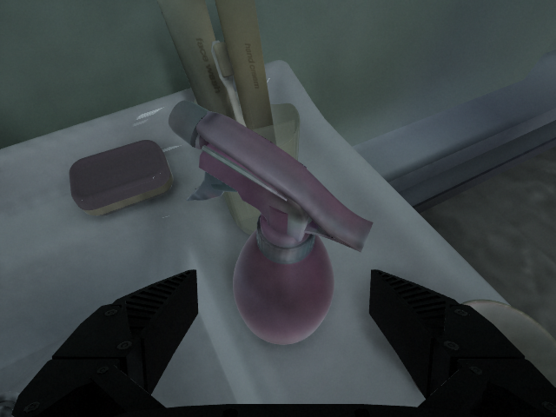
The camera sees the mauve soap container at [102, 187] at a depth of 298 mm.
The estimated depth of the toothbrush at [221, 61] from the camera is 227 mm.
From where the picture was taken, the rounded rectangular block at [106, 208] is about 305 mm away.
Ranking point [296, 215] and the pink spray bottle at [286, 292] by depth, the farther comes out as the pink spray bottle at [286, 292].
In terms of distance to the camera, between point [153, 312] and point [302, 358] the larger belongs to point [302, 358].
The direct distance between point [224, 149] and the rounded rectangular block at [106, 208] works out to 257 mm.
